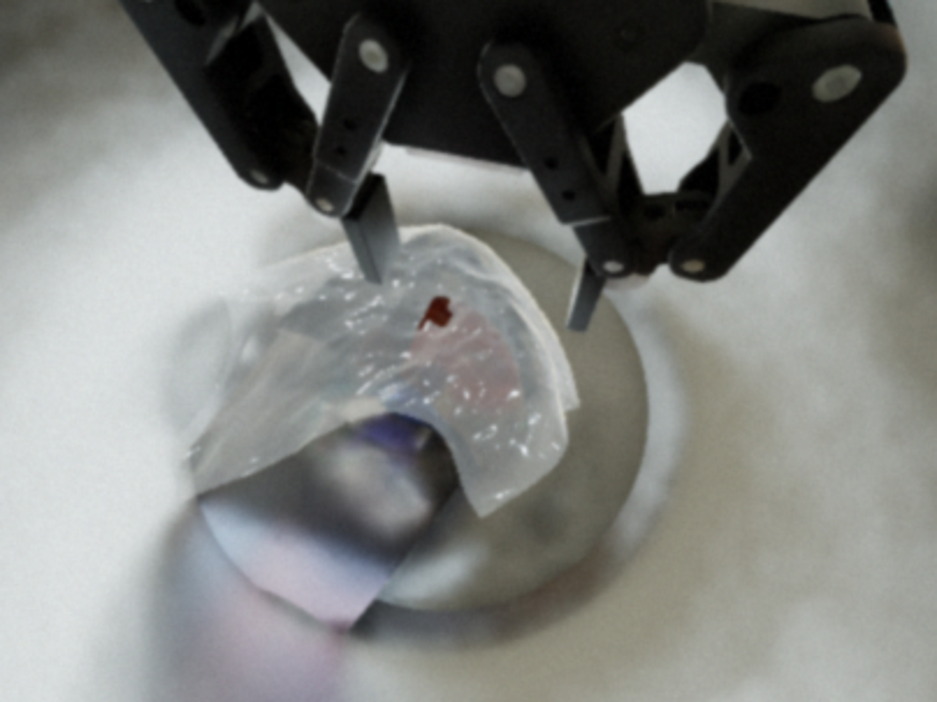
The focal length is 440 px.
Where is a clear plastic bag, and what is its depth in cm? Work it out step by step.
Position in the image: (284, 441)
Opposite edges: (206, 523), (516, 278)
Apparent size = √((516 − 206)² + (523 − 278)²) = 395 px
True size ≈ 15.3 cm
Depth = focal length × true size ÷ apparent size = 440 × 15.3 ÷ 395 = 17.0 cm
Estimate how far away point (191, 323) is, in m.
0.178
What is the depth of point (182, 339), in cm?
17.3
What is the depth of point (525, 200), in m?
0.243
